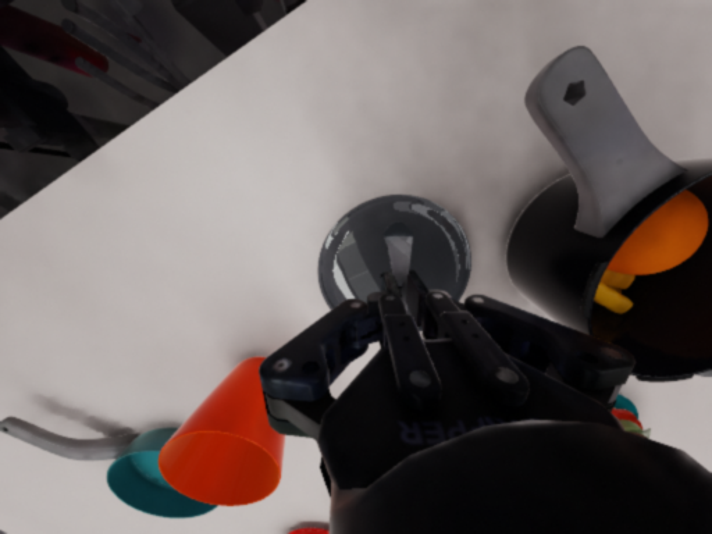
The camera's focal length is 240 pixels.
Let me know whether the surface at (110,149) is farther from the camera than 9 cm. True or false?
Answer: true
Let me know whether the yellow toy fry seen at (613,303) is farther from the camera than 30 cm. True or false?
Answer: false
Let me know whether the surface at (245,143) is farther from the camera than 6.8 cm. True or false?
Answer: true
